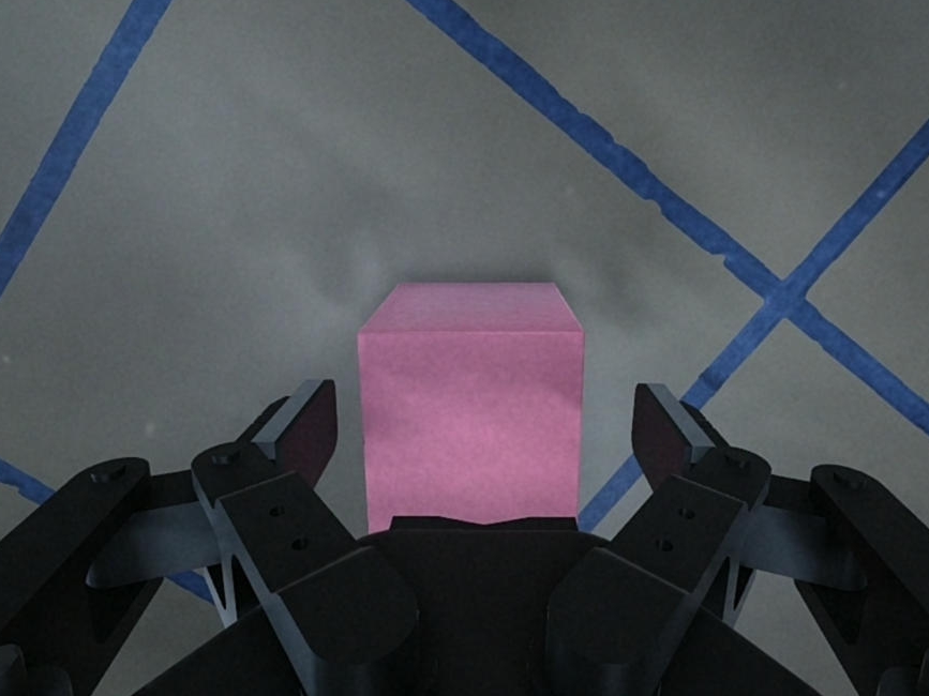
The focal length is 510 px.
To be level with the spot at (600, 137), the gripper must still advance 4.4 centimeters.
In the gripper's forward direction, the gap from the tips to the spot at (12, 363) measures 4.3 centimeters.
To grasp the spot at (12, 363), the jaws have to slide left.
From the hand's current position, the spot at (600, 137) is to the right.
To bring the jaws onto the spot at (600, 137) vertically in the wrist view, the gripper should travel 7.9 centimeters up.
